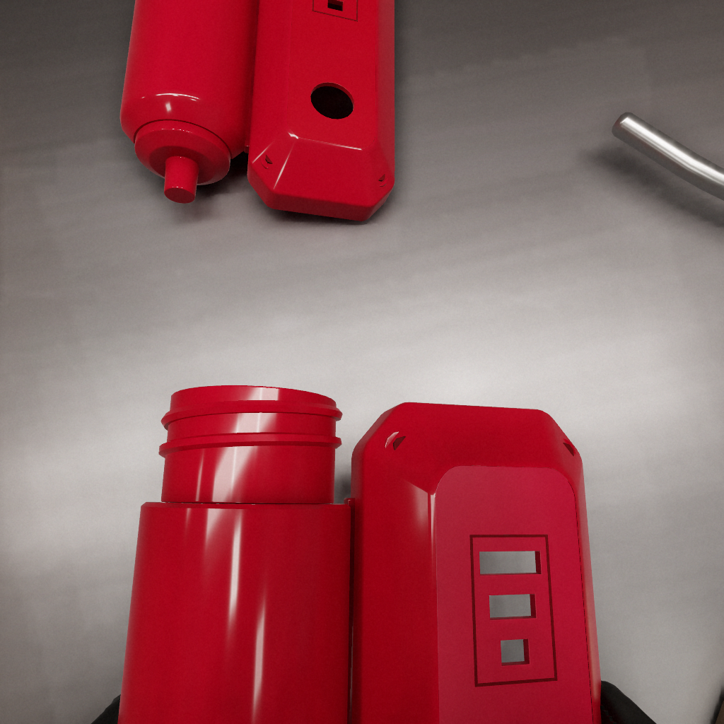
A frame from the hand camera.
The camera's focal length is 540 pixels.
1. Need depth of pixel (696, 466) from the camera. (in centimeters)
14.3 centimeters
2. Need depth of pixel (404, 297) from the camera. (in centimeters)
15.4 centimeters
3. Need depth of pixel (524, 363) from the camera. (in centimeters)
15.0 centimeters
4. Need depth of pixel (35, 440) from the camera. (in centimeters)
14.3 centimeters
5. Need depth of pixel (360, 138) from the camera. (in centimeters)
14.2 centimeters
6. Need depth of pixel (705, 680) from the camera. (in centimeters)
13.1 centimeters
